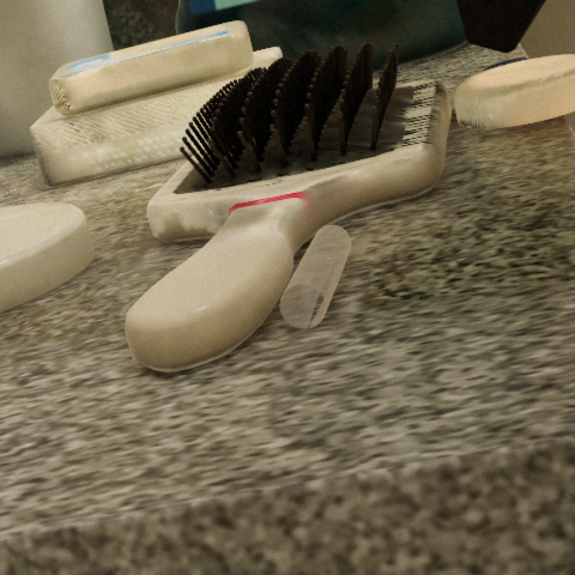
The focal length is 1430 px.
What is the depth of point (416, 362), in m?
0.270
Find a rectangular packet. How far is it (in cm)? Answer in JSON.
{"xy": [144, 60], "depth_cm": 53.2}
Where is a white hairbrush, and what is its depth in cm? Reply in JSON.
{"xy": [294, 140], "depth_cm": 41.5}
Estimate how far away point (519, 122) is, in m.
0.442
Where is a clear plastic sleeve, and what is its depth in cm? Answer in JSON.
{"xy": [325, 265], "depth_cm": 31.8}
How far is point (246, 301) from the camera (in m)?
0.304
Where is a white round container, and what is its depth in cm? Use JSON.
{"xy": [513, 86], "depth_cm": 44.0}
